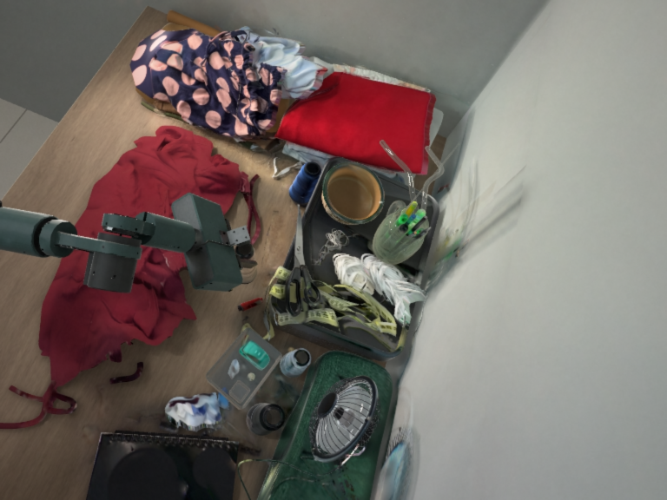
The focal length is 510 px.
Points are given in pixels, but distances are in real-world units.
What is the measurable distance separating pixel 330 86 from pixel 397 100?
0.503ft

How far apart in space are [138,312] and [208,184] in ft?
1.024

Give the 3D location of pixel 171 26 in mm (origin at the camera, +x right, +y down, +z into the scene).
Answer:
(-387, -534, 1218)

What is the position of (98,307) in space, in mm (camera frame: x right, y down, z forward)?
(-422, 104, 917)

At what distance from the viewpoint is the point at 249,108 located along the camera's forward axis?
3.564 feet

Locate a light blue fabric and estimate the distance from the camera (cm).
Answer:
(304, 69), 108.9 cm

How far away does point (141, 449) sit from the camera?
87.4cm

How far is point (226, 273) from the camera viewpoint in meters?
0.795

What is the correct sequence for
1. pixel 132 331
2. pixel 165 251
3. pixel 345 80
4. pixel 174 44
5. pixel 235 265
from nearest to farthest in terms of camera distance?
1. pixel 235 265
2. pixel 132 331
3. pixel 165 251
4. pixel 174 44
5. pixel 345 80

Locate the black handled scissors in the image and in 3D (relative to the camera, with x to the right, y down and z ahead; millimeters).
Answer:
[297,266], at (-65, 29, 925)

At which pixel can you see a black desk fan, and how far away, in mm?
(351, 428), 724 mm

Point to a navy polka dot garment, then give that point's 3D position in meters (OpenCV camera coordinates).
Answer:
(197, 59), at (-0.294, -0.412, 1.104)

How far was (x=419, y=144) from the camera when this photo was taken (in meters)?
1.079

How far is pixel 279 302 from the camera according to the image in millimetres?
907

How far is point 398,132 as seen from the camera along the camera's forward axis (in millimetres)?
1085

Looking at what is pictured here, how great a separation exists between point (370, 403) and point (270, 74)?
69.5cm

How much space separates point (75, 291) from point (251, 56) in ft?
1.908

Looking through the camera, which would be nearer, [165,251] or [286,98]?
[165,251]

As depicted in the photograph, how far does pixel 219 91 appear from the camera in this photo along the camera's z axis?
1.108m

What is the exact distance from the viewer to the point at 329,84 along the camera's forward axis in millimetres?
1147

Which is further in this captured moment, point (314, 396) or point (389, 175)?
point (389, 175)

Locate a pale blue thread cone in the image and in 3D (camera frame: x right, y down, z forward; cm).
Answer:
(285, 365), at (-8.9, 21.4, 94.7)
